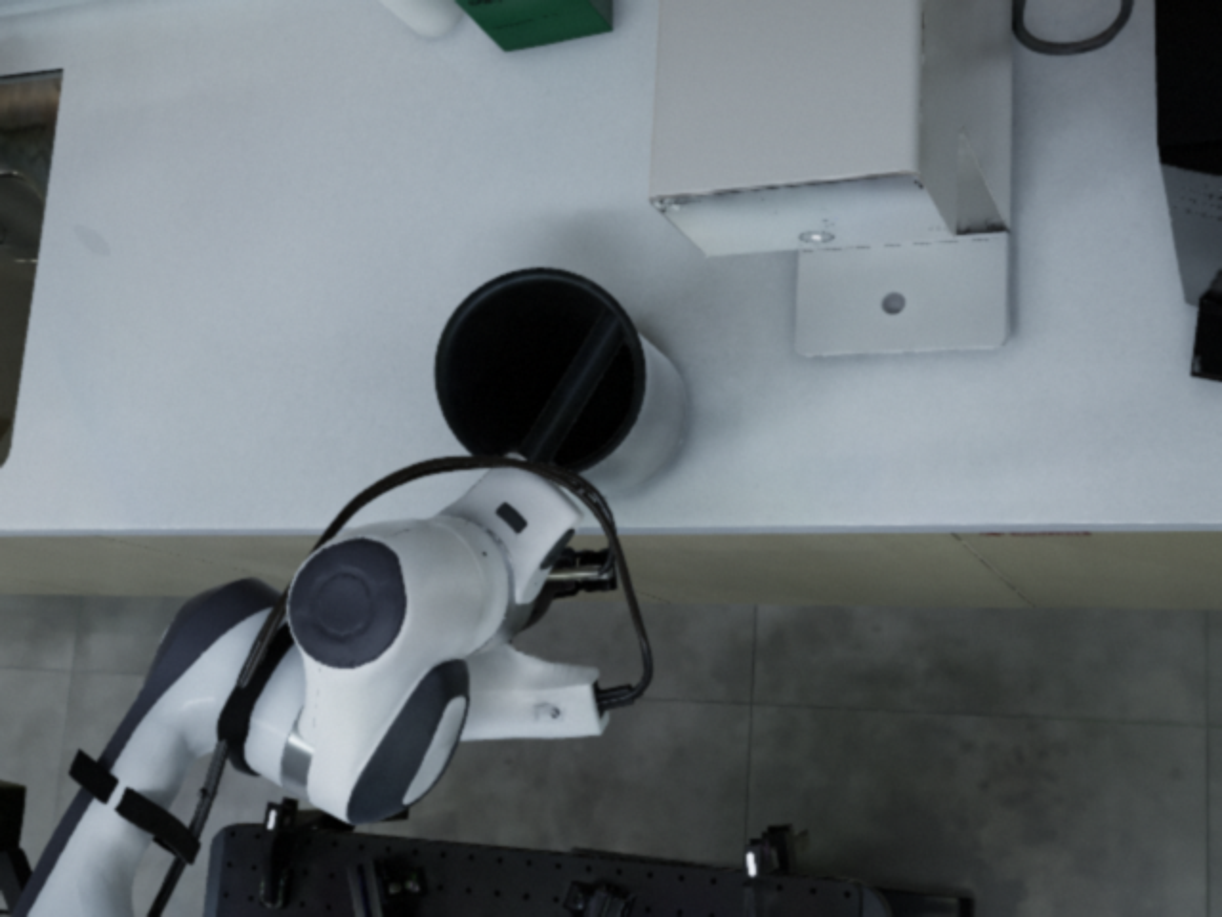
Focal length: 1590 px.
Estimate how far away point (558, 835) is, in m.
2.278
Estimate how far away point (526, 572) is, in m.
0.964
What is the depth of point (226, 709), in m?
0.894
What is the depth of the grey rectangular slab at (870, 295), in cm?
132.8
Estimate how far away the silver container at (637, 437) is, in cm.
139.0
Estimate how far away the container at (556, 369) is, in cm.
131.7
